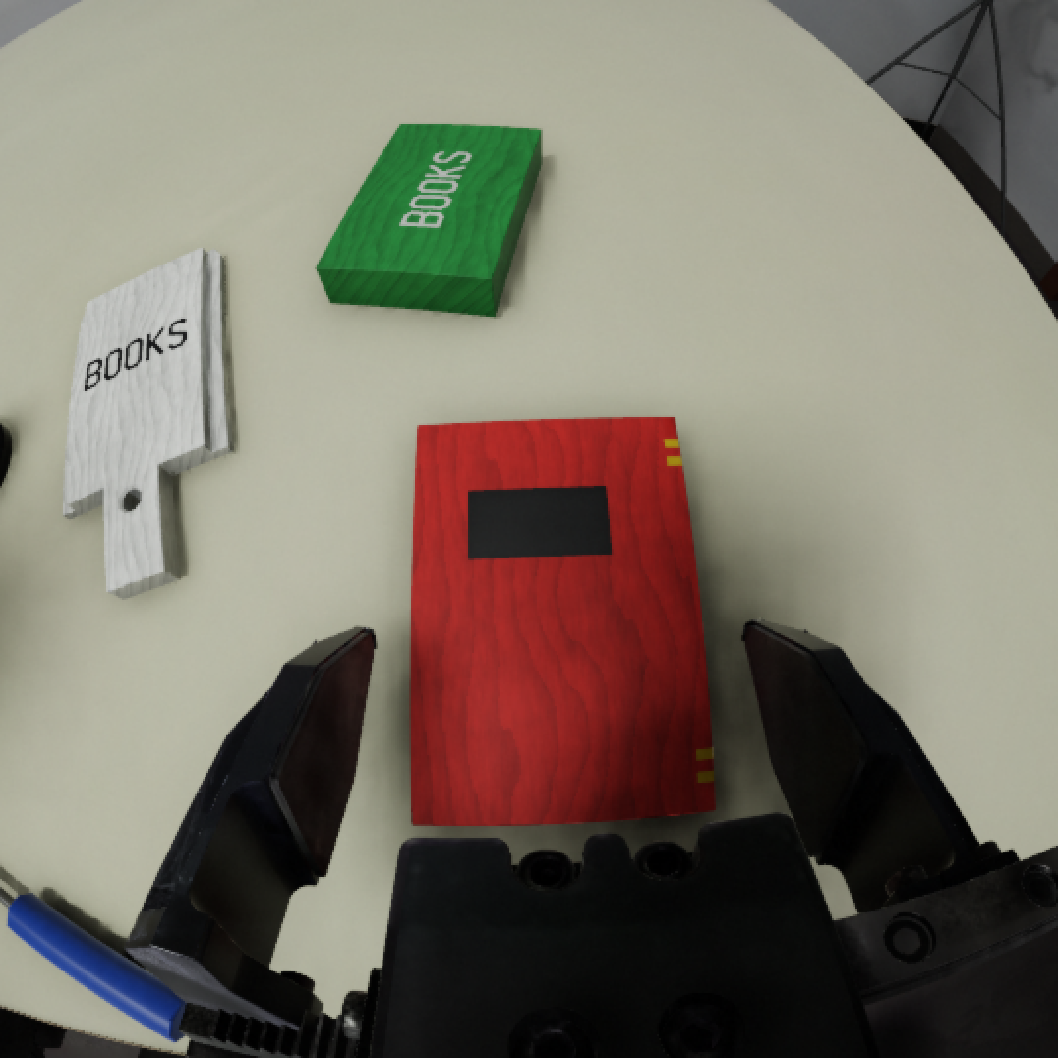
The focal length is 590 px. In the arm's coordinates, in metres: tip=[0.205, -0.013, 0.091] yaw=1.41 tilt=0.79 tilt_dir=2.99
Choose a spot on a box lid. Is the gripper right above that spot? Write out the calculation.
Box lid: pixel (415, 197)
Where the gripper would land: (554, 651)
Error right in the picture: about -0.039 m
Error up in the picture: about 0.149 m
Picture right, in the arm's axes = (cos(yaw), sin(yaw)) = (cos(1.41), sin(1.41)) = (0.160, 0.987)
Picture up, in the arm's axes = (-sin(yaw), cos(yaw)) = (-0.987, 0.160)
Move = error right * picture right + error up * picture up = -0.039 * (0.160, 0.987) + 0.149 * (-0.987, 0.160) = (-0.153, -0.015) m
Target = tip + move = (0.205, -0.013) + (-0.153, -0.015) = (0.052, -0.028) m
Length of the move = sqrt((-0.153)^2 + (-0.015)^2) = 0.154 m
Lined up (within 0.02 m)? 0.154 >= 0.02, so no
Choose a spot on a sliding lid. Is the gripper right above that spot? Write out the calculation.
Sliding lid: pixel (128, 408)
Where the gripper would land: (554, 651)
Error right in the picture: about -0.134 m
Error up in the picture: about 0.079 m
Picture right, in the arm's axes = (cos(yaw), sin(yaw)) = (cos(1.41), sin(1.41)) = (0.160, 0.987)
Picture up, in the arm's axes = (-sin(yaw), cos(yaw)) = (-0.987, 0.160)
Move = error right * picture right + error up * picture up = -0.134 * (0.160, 0.987) + 0.079 * (-0.987, 0.160) = (-0.099, -0.120) m
Target = tip + move = (0.205, -0.013) + (-0.099, -0.120) = (0.106, -0.133) m
Length of the move = sqrt((-0.099)^2 + (-0.120)^2) = 0.156 m
Lined up (within 0.02 m)? 0.156 >= 0.02, so no
